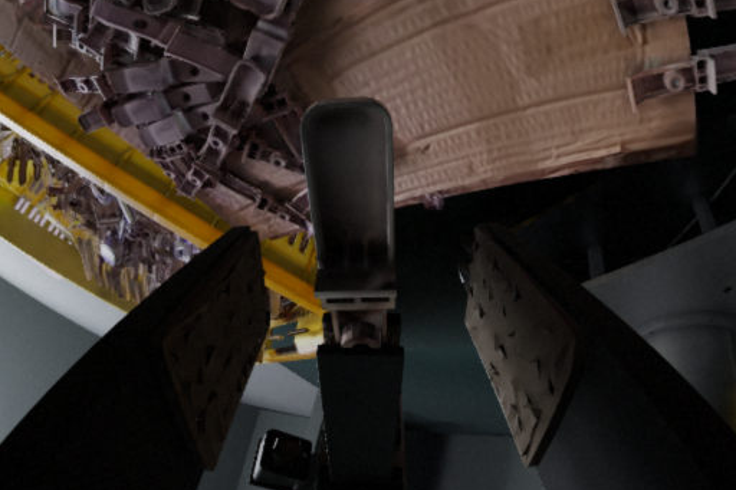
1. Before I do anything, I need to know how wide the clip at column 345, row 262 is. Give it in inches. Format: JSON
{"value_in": 0.8}
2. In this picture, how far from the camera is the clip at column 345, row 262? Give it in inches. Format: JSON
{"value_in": 3.8}
